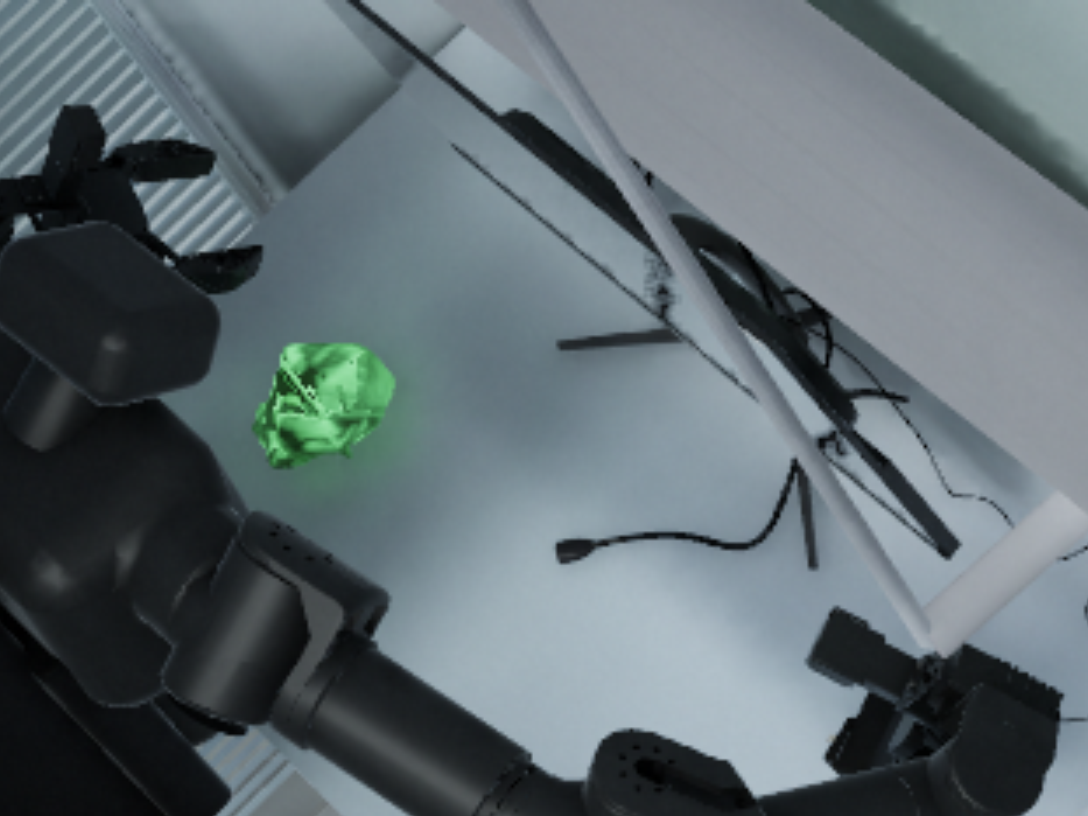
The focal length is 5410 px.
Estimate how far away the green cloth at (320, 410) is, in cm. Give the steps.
Physical span: about 11.0 cm
Edge pixels: (297, 465), (350, 343)
Span in pixels = sqrt((350 - 297)^2 + (465 - 343)^2) = 133 px
Distance = focal length * physical span / span in pixels = 5410 * 11.0 / 133 = 447.4 cm
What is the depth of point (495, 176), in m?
4.452
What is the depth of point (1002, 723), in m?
3.854
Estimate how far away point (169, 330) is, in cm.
382.8
